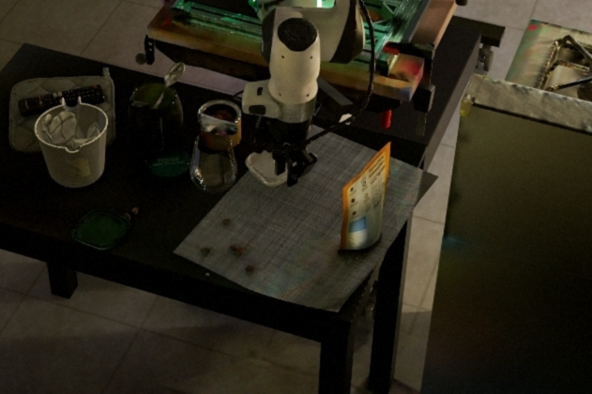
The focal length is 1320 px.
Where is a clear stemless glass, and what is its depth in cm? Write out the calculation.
Location: (208, 175)
Edge pixels: (213, 130), (213, 192)
Span in pixels = 192 - 130 = 62 px
Physical span ≈ 11.7 cm
Distance = focal length × physical span / span in pixels = 1320 × 11.7 / 62 = 249.1 cm
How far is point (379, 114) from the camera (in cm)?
354.0
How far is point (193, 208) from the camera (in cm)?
249.8
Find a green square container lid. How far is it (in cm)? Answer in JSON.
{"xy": [100, 236], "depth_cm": 243.5}
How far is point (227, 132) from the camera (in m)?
2.58
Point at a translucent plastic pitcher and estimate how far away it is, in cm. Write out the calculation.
Location: (68, 173)
Edge pixels: (71, 108), (71, 187)
Span in pixels = 187 - 108 = 79 px
Physical span ≈ 15.4 cm
Distance = focal length × physical span / span in pixels = 1320 × 15.4 / 79 = 257.3 cm
